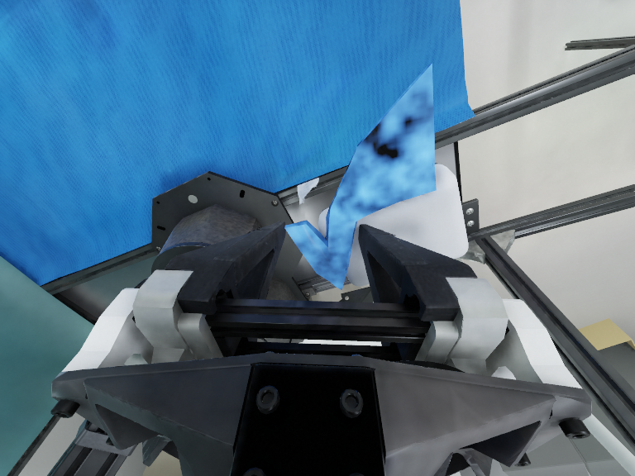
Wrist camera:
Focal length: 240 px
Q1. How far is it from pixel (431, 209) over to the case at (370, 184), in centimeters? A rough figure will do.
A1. About 4 cm

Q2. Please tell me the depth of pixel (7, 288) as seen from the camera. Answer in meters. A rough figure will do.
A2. About 0.39 m

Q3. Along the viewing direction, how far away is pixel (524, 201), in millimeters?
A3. About 1124 mm

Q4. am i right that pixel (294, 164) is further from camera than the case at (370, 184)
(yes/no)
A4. Yes

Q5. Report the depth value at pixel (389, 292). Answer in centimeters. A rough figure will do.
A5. About 13 cm

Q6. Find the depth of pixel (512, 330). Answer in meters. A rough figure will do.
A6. About 0.08 m

